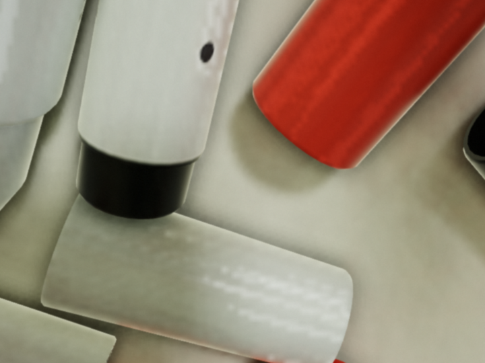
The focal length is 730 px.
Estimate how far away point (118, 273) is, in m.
0.085
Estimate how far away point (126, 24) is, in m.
0.076
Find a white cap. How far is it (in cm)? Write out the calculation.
Pixel: (246, 274)
Opposite edges: (55, 245), (348, 319)
Size in pixels = √((348 - 55)² + (319 - 245)²) = 302 px
Actual size ≈ 3.6 cm
Depth = focal length · actual size / size in pixels = 730 · 3.6 / 302 = 8.7 cm
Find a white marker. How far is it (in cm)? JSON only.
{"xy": [160, 58], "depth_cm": 7.7}
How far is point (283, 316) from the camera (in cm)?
8.8
